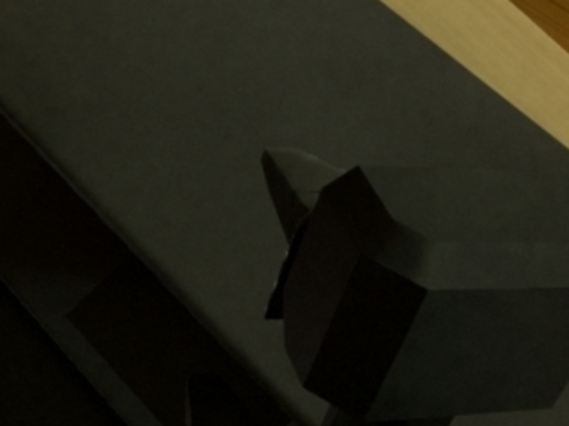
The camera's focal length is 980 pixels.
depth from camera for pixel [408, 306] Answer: 168 millimeters
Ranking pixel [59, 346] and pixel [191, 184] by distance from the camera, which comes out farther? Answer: Pixel [59, 346]
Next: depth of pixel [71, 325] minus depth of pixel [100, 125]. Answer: 116 millimeters
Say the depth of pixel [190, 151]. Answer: 354 millimeters
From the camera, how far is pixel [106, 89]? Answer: 361 millimeters
